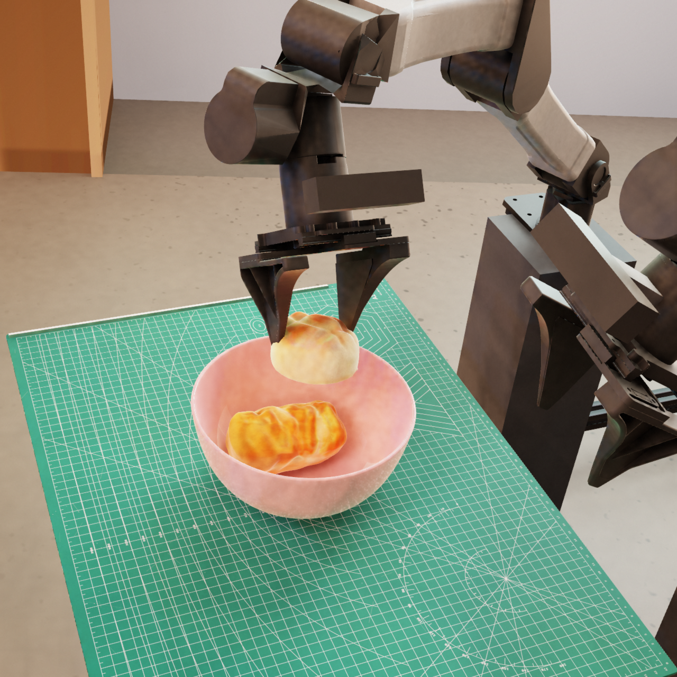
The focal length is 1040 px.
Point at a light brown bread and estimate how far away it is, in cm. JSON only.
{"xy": [335, 348], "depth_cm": 87.3}
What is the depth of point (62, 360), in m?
1.098
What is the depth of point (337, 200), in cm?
76.6
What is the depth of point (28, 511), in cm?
189.1
